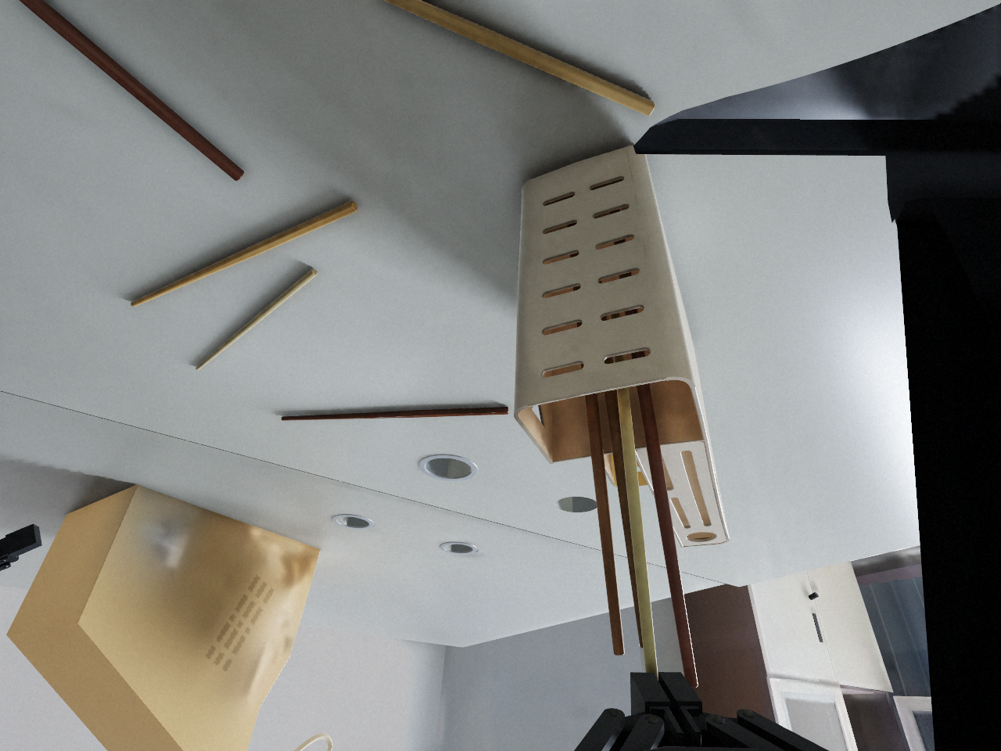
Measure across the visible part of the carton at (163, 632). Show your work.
Actual span ≈ 39.4 cm
Edge pixels: (31, 585), (279, 673)
Span in the image = √((279 − 31)² + (673 − 585)²) = 263 px
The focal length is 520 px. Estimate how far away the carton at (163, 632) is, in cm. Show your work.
Distance = focal length × actual span ÷ span in the image = 520 × 39.4 ÷ 263 = 77.9 cm
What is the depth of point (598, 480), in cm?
24.3
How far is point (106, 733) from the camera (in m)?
0.796
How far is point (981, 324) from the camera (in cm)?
1.4
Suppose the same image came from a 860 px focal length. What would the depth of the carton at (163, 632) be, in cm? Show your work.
Distance = focal length × actual span ÷ span in the image = 860 × 39.4 ÷ 263 = 128.8 cm
